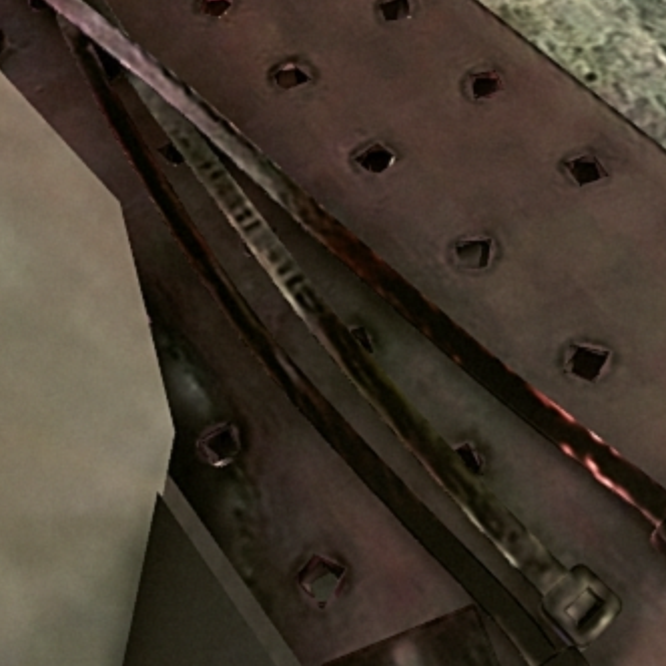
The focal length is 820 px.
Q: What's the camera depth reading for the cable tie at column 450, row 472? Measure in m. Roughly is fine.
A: 0.11
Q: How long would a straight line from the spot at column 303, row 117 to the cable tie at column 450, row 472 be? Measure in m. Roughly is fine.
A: 0.07
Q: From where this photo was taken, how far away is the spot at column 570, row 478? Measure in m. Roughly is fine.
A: 0.12
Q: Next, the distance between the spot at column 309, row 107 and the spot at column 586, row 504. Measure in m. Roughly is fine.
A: 0.08
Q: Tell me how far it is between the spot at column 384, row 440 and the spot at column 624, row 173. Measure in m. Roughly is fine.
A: 0.06
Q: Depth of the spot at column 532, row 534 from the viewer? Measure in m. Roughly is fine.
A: 0.11
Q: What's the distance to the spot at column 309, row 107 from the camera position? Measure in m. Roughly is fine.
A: 0.15
